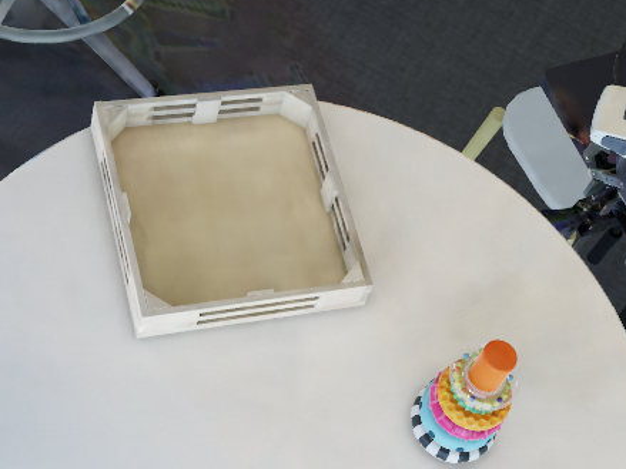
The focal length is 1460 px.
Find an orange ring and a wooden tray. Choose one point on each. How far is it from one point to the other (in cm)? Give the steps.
Orange ring: pixel (462, 415), depth ≈ 165.0 cm
Wooden tray: pixel (245, 217), depth ≈ 182.1 cm
Offset in the image plane ≈ 34.9 cm
Depth offset = 182.1 − 165.0 = 17.1 cm
Straight-line distance = √(offset in the image plane² + depth offset²) = √(34.9² + 17.1²) = 38.9 cm
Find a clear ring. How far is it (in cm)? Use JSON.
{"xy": [484, 398], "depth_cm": 161.4}
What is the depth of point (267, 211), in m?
1.834
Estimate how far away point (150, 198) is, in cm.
179.5
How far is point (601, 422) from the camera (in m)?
1.815
